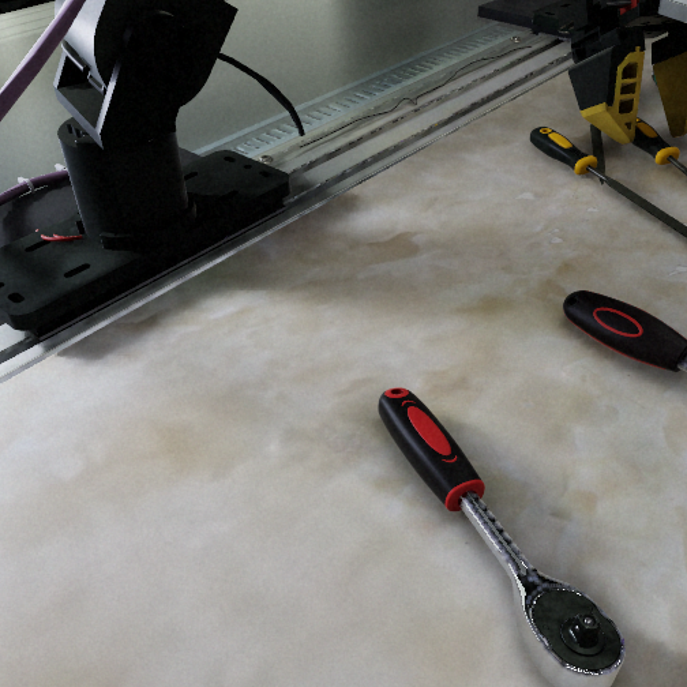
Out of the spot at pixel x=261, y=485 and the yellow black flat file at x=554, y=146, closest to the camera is the spot at pixel x=261, y=485.
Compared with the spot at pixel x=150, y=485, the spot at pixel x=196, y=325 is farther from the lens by 3.4 inches.
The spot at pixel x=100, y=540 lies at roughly 11.4 inches from the camera.
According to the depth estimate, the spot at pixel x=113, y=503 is 11.9 inches from the camera.
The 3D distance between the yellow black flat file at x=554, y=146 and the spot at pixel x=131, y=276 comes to 12.2 inches.
